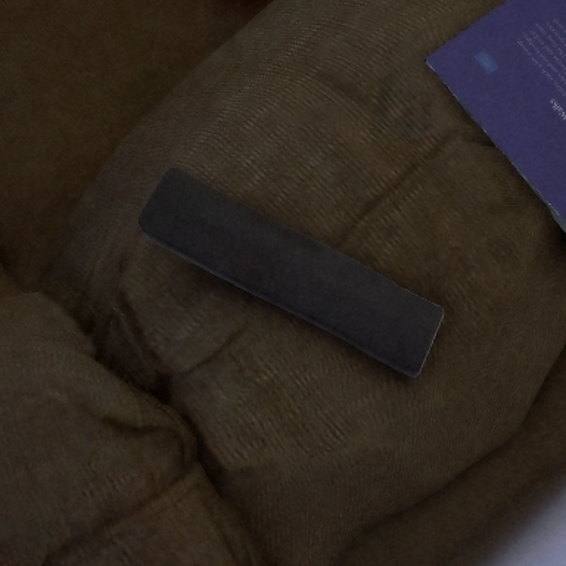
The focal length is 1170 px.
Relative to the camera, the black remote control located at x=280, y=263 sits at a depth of 25.8 inches.
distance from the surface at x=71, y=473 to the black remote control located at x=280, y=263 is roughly 6.3 inches
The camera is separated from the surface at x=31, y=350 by 26.0 inches.
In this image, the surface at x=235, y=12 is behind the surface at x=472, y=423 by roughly 17.2 inches.
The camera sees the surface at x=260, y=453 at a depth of 25.0 inches.
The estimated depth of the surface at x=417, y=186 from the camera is 27.4 inches.
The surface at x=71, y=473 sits 24.1 inches from the camera.
